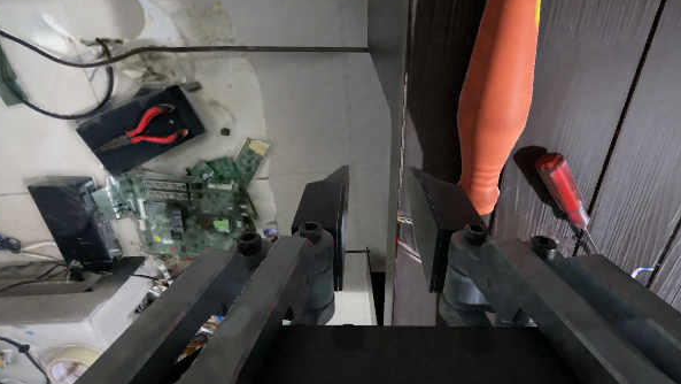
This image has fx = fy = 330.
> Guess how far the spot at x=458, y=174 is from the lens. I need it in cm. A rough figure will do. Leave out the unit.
19
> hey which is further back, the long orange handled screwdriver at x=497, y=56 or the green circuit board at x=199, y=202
green circuit board
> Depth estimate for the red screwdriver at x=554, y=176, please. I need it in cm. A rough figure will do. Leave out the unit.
17
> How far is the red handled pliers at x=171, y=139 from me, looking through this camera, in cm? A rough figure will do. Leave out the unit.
51
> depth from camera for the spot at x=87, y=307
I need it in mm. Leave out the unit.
560
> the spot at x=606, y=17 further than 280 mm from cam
no
